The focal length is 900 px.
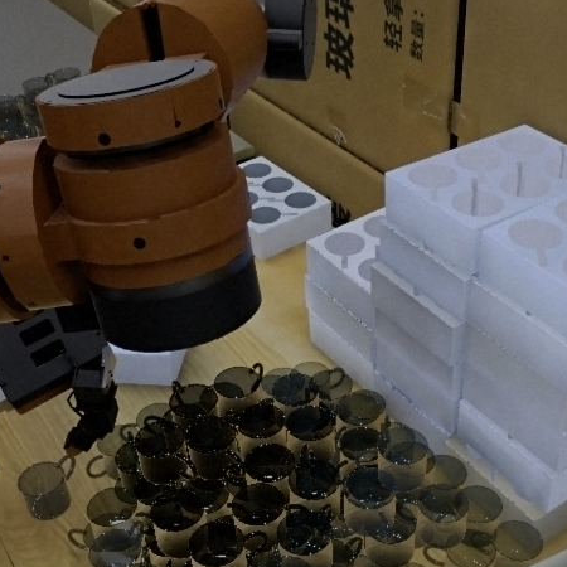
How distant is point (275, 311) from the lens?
1396mm

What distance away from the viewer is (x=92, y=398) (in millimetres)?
959

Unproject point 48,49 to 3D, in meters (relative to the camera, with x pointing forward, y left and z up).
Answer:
(2.152, 0.549, 0.546)

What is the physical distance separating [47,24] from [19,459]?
143.1 cm

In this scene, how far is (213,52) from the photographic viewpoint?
664 mm

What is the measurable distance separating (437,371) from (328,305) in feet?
0.784

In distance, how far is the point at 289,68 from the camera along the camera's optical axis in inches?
33.70

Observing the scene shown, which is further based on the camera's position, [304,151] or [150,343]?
[304,151]

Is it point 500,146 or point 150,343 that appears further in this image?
point 500,146

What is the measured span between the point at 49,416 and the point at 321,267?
424 mm

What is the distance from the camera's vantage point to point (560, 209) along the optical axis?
3.144 ft

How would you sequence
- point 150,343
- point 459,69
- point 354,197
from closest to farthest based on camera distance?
1. point 150,343
2. point 459,69
3. point 354,197

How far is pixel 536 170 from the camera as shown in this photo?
3.300ft

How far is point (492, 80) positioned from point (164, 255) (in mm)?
687

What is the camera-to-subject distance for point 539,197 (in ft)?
3.151

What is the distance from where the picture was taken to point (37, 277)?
0.609 meters

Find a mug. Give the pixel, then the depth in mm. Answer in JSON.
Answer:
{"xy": [179, 508], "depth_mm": 942}

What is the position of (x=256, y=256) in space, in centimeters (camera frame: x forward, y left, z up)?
(151.7, 4.5, 4.5)
